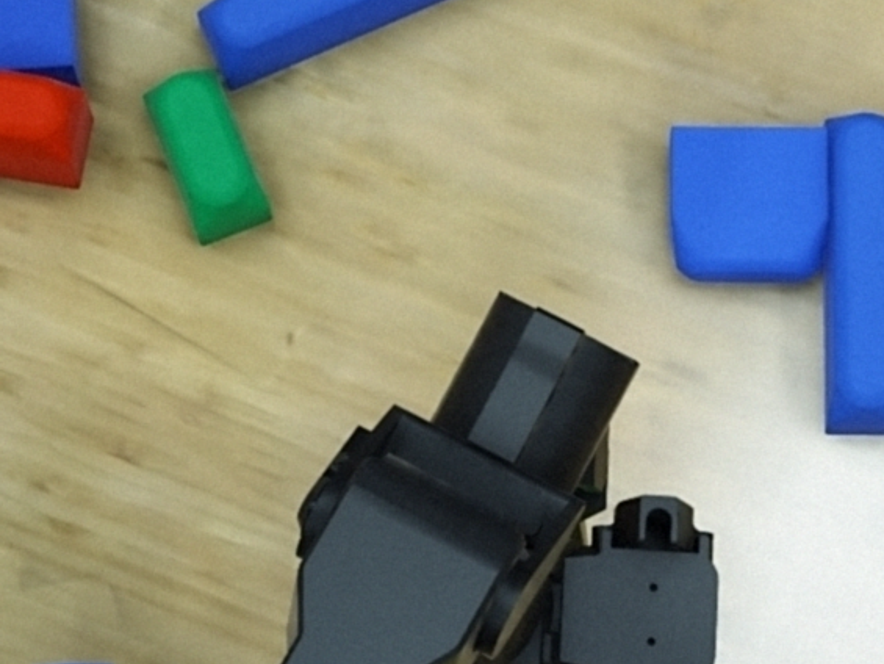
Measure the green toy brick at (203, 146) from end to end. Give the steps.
Real size ≈ 7.0 cm
Endpoints: (175, 75), (238, 232)
Size in the image = √((238 − 175)² + (232 − 75)²) = 169 px
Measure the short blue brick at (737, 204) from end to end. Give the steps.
Real size ≈ 6.4 cm
Endpoints: (669, 204), (828, 204)
Size in the image = 828 − 669 = 159 px
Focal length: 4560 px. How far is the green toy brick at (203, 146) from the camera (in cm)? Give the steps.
Depth = focal length × real size / size in the image = 4560 × 7.0 / 169 = 188.9 cm
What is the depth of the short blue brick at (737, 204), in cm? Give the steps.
Depth = focal length × real size / size in the image = 4560 × 6.4 / 159 = 183.5 cm
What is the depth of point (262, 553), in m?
1.827
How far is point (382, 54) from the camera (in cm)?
188.5
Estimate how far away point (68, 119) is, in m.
1.817
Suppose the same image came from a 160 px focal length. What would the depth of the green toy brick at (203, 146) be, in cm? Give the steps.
Depth = focal length × real size / size in the image = 160 × 7.0 / 169 = 6.6 cm
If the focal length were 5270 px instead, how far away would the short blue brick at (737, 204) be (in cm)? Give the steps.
Depth = focal length × real size / size in the image = 5270 × 6.4 / 159 = 212.1 cm
